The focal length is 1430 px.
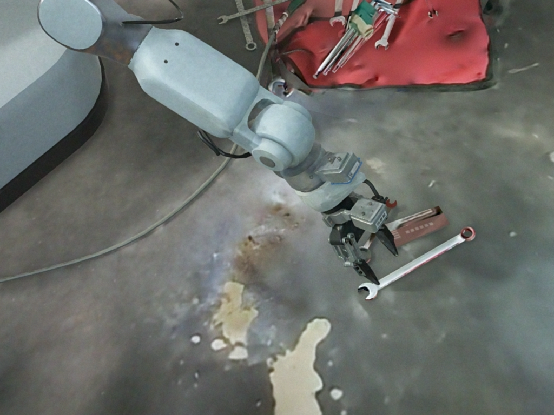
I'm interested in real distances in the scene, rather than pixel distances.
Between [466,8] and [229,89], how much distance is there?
0.698 meters

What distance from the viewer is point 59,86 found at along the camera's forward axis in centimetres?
230.9

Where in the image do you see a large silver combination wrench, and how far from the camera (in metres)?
(449, 245), 2.310 metres

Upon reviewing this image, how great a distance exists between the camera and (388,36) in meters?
2.583

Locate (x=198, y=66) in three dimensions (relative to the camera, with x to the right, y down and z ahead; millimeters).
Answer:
(-114, -205, 2079)

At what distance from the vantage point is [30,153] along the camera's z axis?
2.346 meters

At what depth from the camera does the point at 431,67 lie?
2.536 m

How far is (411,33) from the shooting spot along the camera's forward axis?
2.587 m

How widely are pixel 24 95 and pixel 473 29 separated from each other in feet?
2.715

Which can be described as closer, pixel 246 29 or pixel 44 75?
pixel 44 75

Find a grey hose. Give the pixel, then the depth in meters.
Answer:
[129, 241], 2.366 meters

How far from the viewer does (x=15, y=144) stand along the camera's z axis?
230.4 cm

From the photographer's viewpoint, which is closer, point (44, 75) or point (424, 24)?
point (44, 75)

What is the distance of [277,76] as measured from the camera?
2547 millimetres

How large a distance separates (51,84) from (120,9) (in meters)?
0.289

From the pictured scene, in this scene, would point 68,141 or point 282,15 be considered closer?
point 68,141

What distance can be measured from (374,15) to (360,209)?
0.565 meters

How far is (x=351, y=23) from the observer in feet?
8.492

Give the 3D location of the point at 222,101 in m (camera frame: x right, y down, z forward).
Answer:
(-0.079, -0.153, 2.074)
